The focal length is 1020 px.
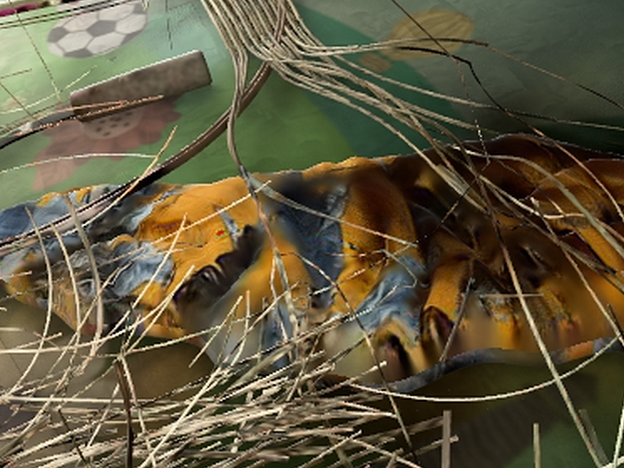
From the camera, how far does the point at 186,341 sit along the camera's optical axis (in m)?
0.535

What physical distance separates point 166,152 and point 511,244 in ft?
0.851

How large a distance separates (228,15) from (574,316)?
1.363 feet

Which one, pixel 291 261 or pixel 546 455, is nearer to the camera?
pixel 546 455

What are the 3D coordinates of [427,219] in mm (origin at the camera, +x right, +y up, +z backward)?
(59, 7, -522)

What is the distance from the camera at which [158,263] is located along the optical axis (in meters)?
0.549

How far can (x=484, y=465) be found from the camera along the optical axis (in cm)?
44.8

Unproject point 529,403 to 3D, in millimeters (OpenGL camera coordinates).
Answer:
(100, -78, -467)

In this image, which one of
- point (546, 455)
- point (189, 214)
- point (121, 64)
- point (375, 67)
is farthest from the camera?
point (121, 64)

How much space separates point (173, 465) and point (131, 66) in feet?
1.217

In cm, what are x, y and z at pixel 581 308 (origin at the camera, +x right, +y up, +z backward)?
(12.5, -3.4, -46.9)

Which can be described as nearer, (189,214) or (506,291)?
(506,291)

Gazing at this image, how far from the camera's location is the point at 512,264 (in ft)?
1.621

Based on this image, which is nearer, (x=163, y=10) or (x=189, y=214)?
(x=189, y=214)

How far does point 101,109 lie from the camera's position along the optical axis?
69.5 centimetres

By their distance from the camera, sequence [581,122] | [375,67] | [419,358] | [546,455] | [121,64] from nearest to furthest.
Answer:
1. [546,455]
2. [419,358]
3. [581,122]
4. [375,67]
5. [121,64]

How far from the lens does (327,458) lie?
18.37 inches

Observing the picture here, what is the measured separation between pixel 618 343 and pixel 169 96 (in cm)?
36.2

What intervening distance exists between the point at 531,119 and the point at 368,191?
138 mm

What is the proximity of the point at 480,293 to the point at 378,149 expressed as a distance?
0.559 feet

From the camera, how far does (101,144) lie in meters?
0.685

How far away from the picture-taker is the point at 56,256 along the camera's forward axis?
0.588 meters

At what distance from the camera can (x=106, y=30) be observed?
79.7 centimetres
